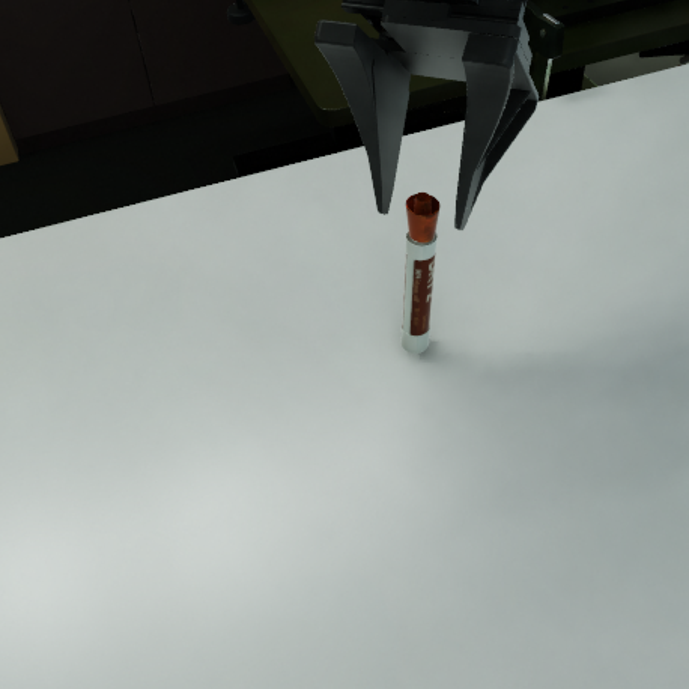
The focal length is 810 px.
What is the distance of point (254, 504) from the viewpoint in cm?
45.3

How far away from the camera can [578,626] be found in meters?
0.405

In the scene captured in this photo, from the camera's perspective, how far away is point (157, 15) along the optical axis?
6.572 feet

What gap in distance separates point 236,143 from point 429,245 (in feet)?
5.884

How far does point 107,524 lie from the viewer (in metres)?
0.448

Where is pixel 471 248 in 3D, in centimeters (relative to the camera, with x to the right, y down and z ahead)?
(9.0, -6.9, 58.1)

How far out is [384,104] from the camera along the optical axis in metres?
0.409

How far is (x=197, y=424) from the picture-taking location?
490mm

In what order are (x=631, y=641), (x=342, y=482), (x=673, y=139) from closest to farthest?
(x=631, y=641), (x=342, y=482), (x=673, y=139)

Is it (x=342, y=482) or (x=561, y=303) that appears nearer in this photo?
(x=342, y=482)

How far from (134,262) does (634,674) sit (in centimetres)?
40.5

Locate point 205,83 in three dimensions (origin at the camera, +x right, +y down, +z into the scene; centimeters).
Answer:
(-38.8, -72.9, 218.7)

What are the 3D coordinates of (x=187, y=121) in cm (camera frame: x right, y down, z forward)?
(-44.7, -63.5, 223.2)

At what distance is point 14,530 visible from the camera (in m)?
0.448

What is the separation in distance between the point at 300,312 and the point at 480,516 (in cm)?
18.4

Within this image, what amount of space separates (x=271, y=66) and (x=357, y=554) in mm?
2010

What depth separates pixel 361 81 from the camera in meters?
0.384

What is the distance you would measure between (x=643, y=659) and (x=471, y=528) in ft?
0.310

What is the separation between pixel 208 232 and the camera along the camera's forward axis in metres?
0.609

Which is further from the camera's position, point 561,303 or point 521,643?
point 561,303

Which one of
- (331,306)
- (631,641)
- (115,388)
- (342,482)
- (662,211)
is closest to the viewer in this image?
(631,641)

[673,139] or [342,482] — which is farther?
[673,139]

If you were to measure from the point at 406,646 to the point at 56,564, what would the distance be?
18.7 cm
